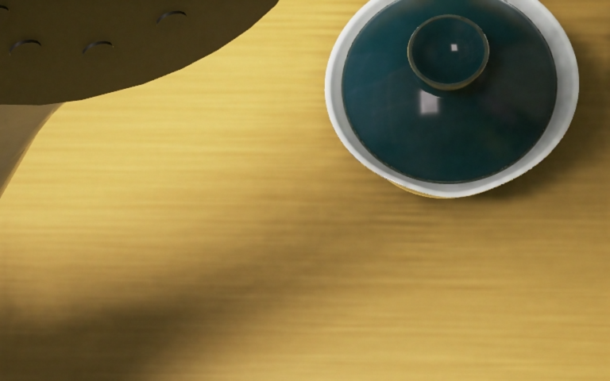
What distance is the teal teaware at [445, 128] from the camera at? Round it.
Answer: 0.52 m
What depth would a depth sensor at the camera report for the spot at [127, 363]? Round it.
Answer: 0.56 m
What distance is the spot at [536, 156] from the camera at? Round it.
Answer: 0.52 m
